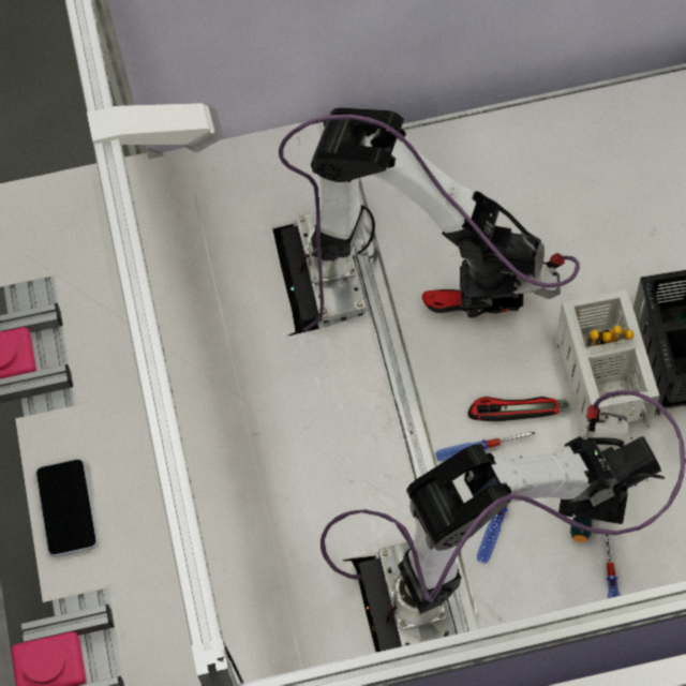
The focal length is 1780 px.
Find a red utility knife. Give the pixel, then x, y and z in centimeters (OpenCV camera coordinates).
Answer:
(441,304), at (16.4, -6.4, 296.7)

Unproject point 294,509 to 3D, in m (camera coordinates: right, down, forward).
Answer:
(-0.078, 0.268, 2.853)

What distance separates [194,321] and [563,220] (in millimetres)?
657

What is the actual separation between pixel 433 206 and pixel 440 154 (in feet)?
1.528

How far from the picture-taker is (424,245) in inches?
120.14

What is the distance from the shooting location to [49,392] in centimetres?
297.0

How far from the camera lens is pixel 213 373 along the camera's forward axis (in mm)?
2961

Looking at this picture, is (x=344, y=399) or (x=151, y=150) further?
(x=151, y=150)

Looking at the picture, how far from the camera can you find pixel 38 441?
292.1 centimetres

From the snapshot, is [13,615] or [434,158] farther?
[13,615]

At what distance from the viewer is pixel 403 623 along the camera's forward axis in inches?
107.49

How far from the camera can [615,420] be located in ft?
8.825

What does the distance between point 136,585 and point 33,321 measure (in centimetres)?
49.6

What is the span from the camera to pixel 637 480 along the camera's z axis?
2.578m

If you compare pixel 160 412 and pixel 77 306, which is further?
pixel 77 306

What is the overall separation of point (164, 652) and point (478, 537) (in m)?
0.525

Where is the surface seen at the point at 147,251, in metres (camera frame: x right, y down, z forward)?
(-0.338, -0.158, 3.066)

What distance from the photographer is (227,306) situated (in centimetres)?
301.5

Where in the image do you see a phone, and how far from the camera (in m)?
[64, 510], 2.857 m
